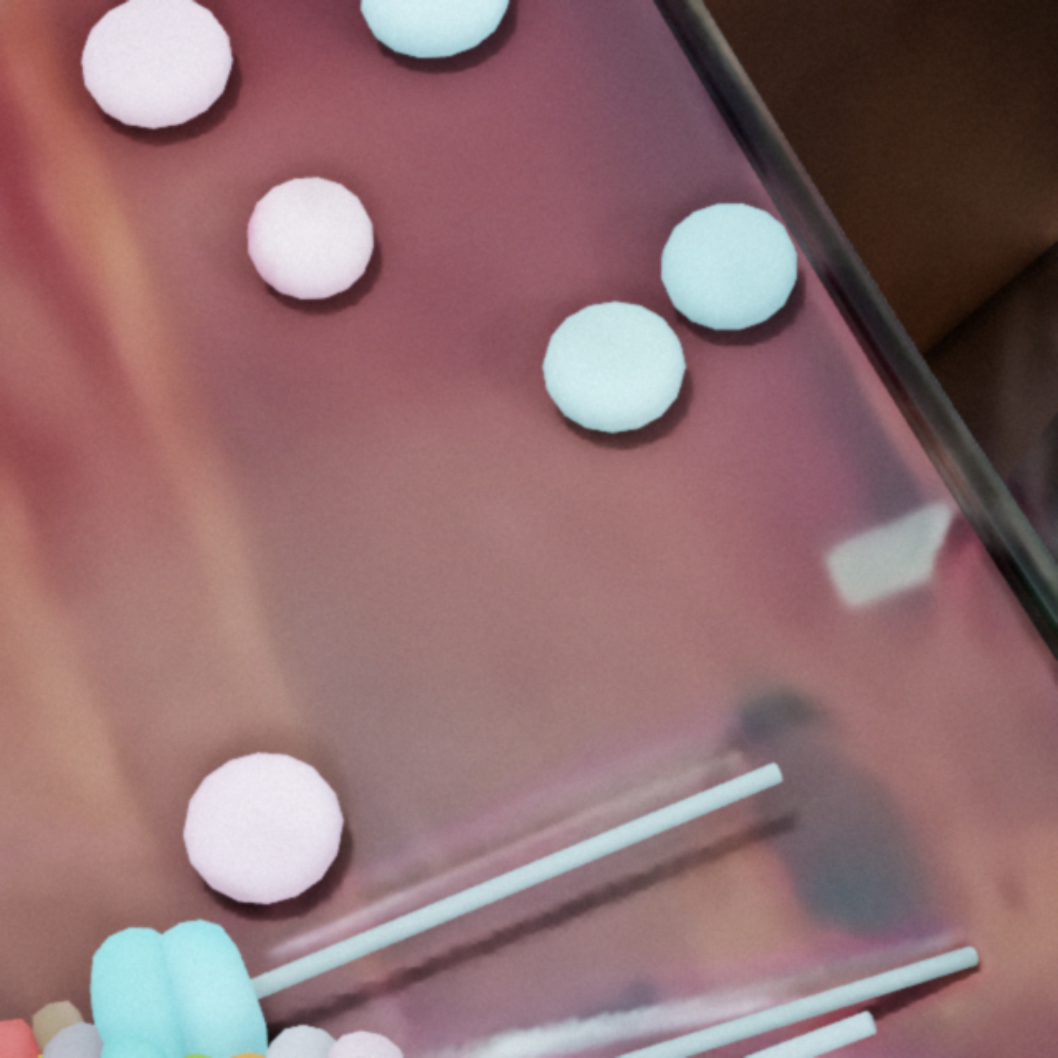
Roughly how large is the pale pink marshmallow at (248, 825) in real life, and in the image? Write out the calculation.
Real span ≈ 2.4 cm
Endpoints: (187, 814), (338, 842)
Span in the image = √((338 - 187)² + (842 - 814)²) = 154 px
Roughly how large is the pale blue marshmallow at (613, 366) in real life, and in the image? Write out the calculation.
Real span ≈ 2.3 cm
Endpoints: (545, 378), (682, 355)
Span in the image = √((682 - 545)² + (378 - 355)²) = 139 px
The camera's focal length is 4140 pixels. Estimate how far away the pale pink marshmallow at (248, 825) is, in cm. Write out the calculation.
Distance from the camera = focal length × real span / span in the image = 4140 × 2.4 / 154 = 64.5 cm
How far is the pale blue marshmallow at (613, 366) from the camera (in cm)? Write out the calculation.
Distance from the camera = focal length × real span / span in the image = 4140 × 2.3 / 139 = 68.5 cm
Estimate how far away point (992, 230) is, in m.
1.418
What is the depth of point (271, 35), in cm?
73.7
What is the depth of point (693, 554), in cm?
67.5
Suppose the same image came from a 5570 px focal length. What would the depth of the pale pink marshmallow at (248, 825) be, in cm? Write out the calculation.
Distance from the camera = focal length × real span / span in the image = 5570 × 2.4 / 154 = 86.8 cm
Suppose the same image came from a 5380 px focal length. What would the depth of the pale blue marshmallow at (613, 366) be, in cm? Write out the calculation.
Distance from the camera = focal length × real span / span in the image = 5380 × 2.3 / 139 = 89.0 cm
